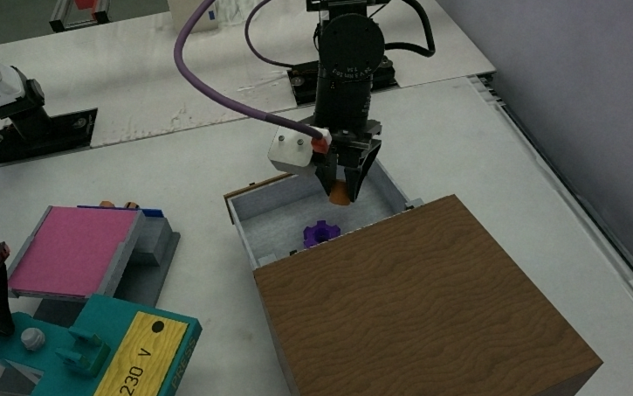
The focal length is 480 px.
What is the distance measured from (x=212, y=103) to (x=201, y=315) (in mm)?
465

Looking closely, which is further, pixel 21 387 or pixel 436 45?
pixel 436 45

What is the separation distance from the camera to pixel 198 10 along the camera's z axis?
429 mm

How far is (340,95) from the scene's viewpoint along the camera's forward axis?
0.48 metres

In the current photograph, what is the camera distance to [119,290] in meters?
0.67

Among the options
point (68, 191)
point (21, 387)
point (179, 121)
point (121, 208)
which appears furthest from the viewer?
point (179, 121)

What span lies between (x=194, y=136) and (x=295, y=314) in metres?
0.56

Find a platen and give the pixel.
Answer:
[50, 267]

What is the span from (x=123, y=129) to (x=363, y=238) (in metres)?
0.64

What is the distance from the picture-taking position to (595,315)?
0.63 m

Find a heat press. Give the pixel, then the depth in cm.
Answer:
(44, 363), 46.7 cm

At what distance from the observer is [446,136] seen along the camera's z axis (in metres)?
0.84

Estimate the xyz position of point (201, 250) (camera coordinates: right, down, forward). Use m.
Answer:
(-0.176, 0.079, 0.716)

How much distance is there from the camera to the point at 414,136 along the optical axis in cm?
84.9

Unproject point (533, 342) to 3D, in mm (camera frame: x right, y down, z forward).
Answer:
(164, 109, 393)

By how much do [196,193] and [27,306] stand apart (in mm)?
300

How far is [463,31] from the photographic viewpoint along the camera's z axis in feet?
3.46

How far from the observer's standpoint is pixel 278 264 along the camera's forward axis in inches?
17.66

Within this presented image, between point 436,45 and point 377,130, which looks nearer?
point 377,130
